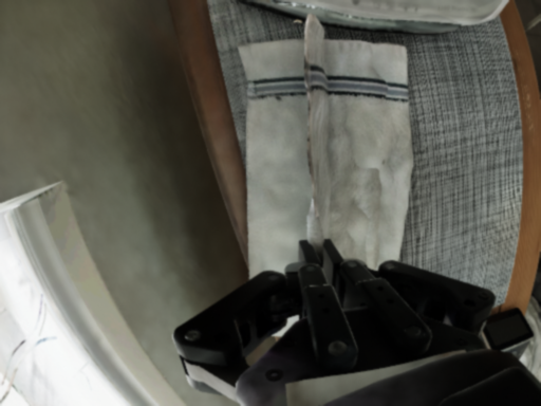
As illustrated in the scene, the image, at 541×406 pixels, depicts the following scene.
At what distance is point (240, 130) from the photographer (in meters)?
0.23

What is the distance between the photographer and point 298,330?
0.08 metres

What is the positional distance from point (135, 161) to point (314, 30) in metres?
0.20

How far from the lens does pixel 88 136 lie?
178 mm

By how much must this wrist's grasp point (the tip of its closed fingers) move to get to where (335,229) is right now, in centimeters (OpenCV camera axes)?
(3.2, -0.8, 7.4)

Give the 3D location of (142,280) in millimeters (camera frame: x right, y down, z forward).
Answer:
(-114, 69, 212)

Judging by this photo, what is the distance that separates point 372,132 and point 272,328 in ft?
0.59

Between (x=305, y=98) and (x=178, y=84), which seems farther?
(x=178, y=84)

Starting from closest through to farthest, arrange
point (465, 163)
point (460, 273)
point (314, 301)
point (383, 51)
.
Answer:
point (314, 301) → point (383, 51) → point (465, 163) → point (460, 273)

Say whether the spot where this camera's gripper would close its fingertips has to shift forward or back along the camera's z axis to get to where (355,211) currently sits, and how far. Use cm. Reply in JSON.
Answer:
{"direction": "forward", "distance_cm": 7.4}

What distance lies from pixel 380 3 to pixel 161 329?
13.49 inches

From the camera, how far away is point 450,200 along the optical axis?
24.2 cm

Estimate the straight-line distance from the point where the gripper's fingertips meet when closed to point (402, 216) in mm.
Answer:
117

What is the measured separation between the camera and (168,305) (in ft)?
0.79

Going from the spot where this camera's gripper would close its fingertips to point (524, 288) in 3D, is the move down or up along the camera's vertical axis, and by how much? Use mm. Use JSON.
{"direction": "down", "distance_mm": 101}

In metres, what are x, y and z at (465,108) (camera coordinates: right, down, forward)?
(0.202, -0.098, 0.214)

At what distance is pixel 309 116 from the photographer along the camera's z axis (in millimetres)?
154

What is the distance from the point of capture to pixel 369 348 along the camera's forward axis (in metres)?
0.07

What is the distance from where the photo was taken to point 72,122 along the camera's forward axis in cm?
16.0

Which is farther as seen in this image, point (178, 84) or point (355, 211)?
point (178, 84)

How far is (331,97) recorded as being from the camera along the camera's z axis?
0.700 feet

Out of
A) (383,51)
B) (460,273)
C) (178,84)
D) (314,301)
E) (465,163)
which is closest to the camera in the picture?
(314,301)

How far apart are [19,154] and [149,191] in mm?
155

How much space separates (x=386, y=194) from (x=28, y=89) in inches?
11.90

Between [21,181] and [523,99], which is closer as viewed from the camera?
[21,181]

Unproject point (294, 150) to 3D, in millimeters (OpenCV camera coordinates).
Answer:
(21, -46, 232)

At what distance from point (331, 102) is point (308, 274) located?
0.16m
